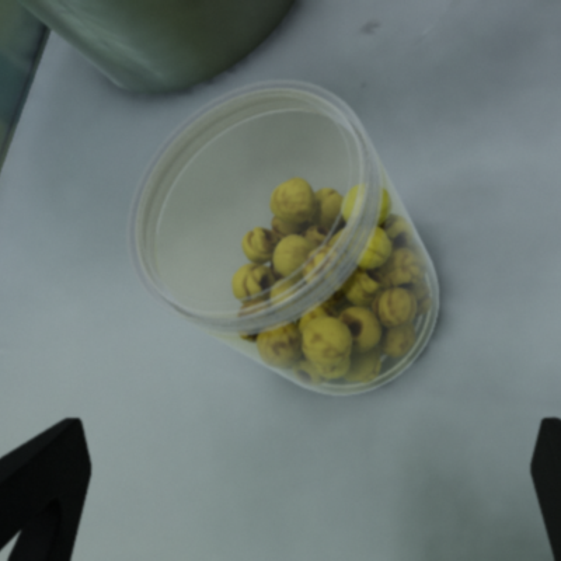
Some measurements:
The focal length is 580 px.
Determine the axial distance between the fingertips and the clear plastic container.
Roughly 108 mm
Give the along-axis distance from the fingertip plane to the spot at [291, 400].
Roughly 151 mm
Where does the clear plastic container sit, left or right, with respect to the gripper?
Left
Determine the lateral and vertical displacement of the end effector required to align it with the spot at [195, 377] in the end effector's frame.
61 mm to the left, 120 mm down
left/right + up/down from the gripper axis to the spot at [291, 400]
7 mm to the left, 113 mm down
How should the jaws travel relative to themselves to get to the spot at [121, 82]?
136 mm to the left, 13 mm up, 371 mm forward
